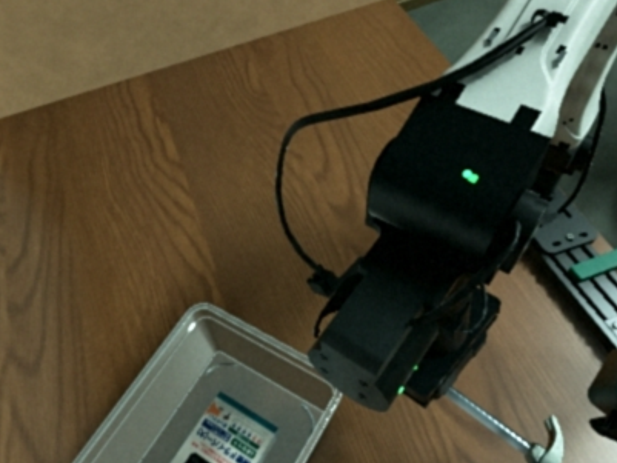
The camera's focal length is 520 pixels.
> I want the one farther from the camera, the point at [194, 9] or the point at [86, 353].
point at [194, 9]
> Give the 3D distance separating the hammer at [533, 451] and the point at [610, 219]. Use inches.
54.0
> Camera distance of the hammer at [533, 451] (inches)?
17.5
